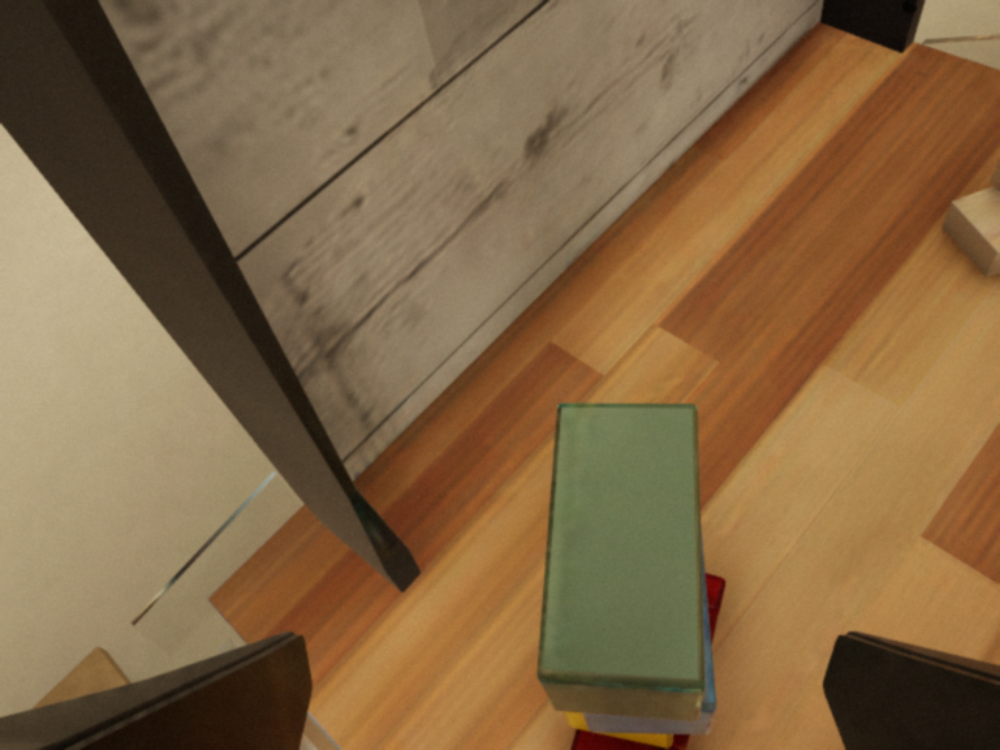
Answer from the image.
The green arch block seen at <612, 503> is approximately 3.0 centimetres in width.
In the real world, the longest dimension of the green arch block seen at <612, 503> is about 6.4 centimetres.
From the lens, the green arch block seen at <612, 503> is about 17.3 centimetres away.
